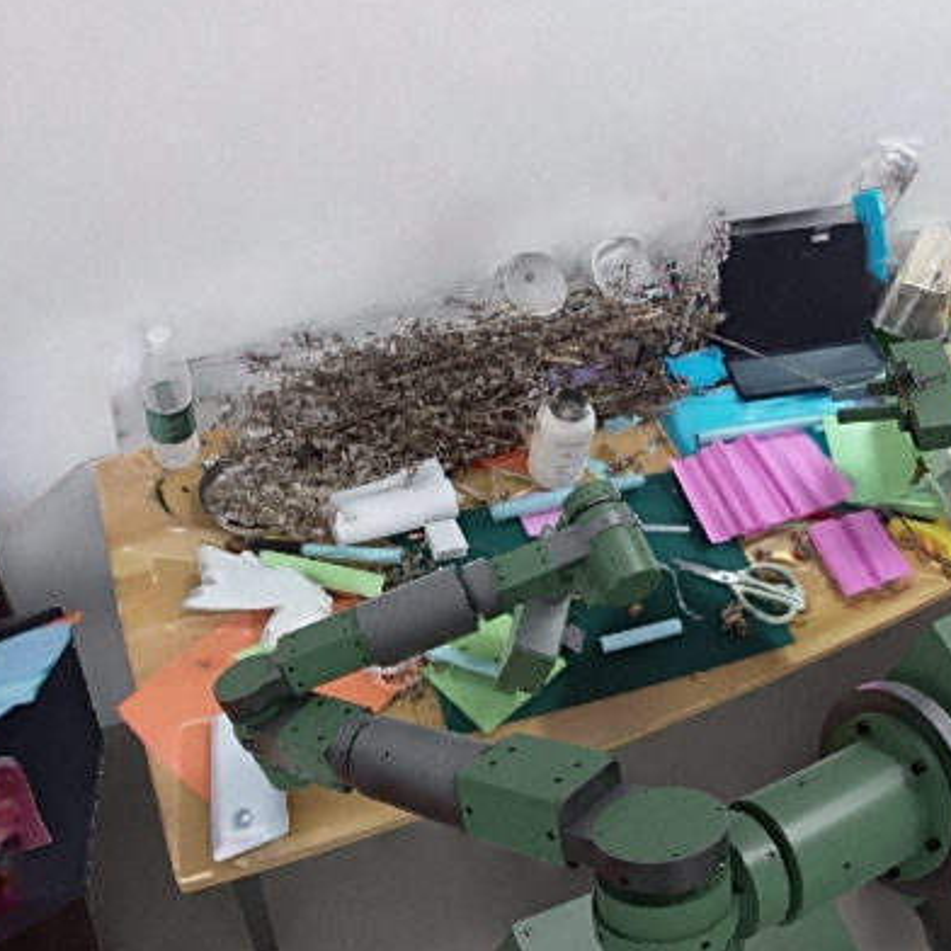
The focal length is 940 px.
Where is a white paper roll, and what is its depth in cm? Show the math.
Location: (355, 522)
Edge pixels: (327, 516), (450, 485)
Size in the image = sqrt((450 - 327)^2 + (516 - 485)^2) = 127 px
Physical size ≈ 15.8 cm
Distance from the camera = focal length * physical size / size in the image = 940 * 15.8 / 127 = 116.9 cm
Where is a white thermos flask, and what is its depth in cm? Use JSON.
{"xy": [554, 428], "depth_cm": 114.9}
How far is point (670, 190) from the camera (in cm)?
126.1
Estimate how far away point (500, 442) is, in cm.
121.2
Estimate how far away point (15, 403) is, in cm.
110.6
